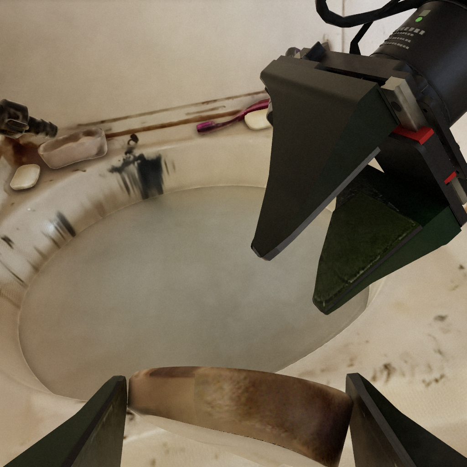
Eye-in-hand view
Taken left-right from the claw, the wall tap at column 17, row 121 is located 6.2 inches left.
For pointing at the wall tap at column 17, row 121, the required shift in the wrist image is up.
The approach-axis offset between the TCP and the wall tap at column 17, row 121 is 6.9 inches.
